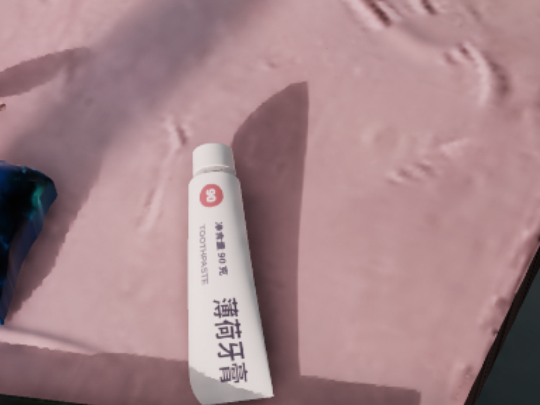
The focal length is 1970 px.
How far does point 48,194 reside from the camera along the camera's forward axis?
128.4 centimetres

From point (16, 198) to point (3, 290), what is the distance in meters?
0.063

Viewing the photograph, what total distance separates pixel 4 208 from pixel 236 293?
0.517 ft

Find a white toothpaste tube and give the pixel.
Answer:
(220, 224)

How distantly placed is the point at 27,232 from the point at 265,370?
0.180m

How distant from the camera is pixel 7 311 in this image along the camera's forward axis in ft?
4.086

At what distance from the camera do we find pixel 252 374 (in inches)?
48.05

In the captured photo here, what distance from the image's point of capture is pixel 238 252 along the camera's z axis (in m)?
1.253

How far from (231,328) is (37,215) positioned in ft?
0.489

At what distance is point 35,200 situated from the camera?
1268 mm

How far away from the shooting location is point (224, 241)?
1254 millimetres

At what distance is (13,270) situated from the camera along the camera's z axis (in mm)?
1251

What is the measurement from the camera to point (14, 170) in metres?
1.271

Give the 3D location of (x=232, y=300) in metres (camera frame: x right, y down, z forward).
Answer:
(-0.023, 0.062, 1.239)

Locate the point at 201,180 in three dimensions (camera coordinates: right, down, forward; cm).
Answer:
(-4.4, -1.4, 127.4)
